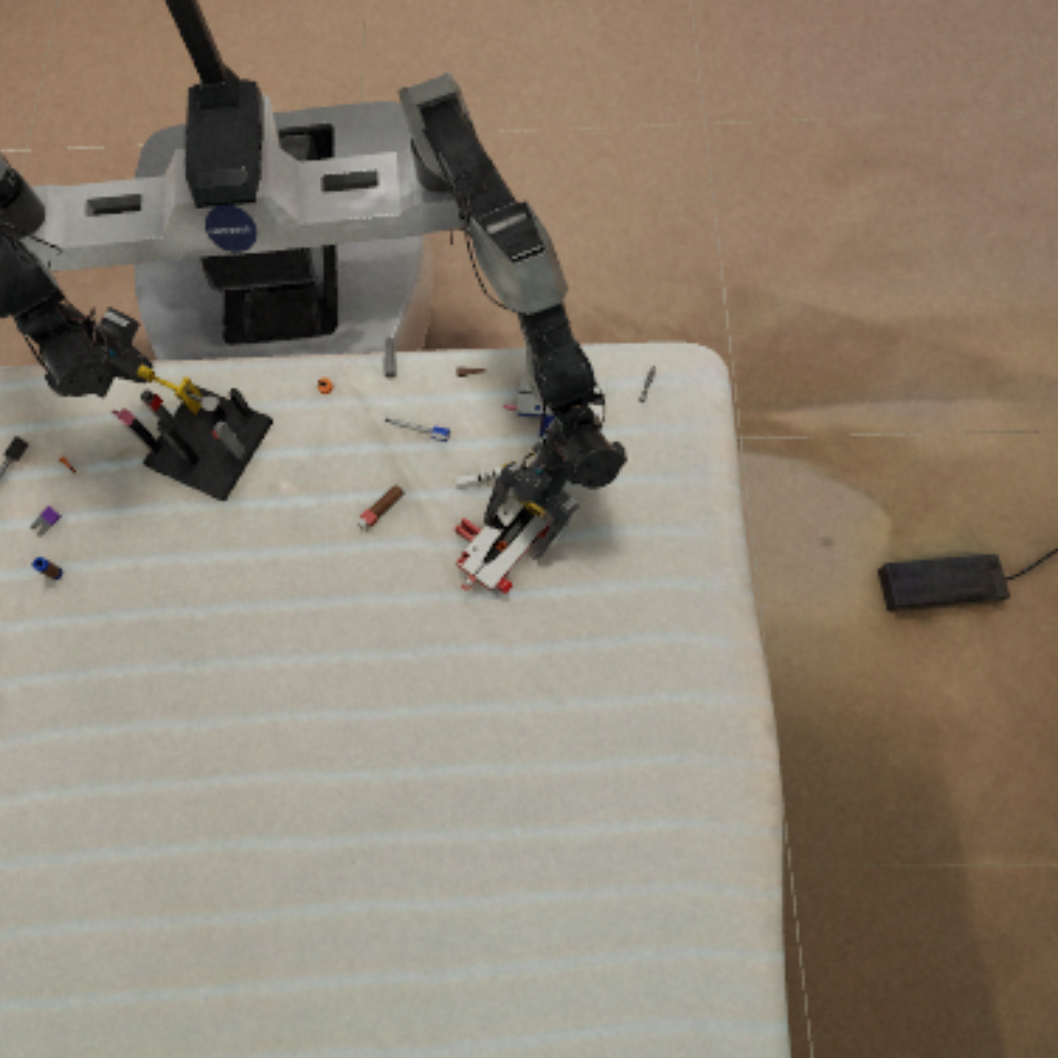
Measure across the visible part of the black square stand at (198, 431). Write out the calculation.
Actual span ≈ 17.2 cm
Edge pixels: (141, 397), (250, 462)
Apparent span = sqrt((250 - 141)^2 + (462 - 397)^2) = 127 px
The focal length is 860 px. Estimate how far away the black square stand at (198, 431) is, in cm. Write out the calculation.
Depth = focal length * actual span / apparent span = 860 * 17.2 / 127 = 116.5 cm
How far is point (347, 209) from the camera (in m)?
1.348
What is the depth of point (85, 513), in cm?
126.8
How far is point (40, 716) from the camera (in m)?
1.170
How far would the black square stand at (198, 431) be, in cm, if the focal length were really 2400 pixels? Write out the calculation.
Depth = focal length * actual span / apparent span = 2400 * 17.2 / 127 = 325.0 cm
